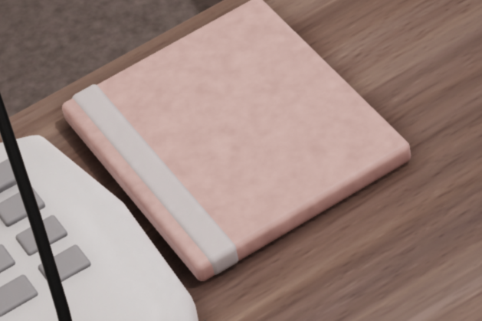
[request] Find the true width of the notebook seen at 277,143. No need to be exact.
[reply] About 8 cm
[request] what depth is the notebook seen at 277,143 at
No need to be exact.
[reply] About 57 cm
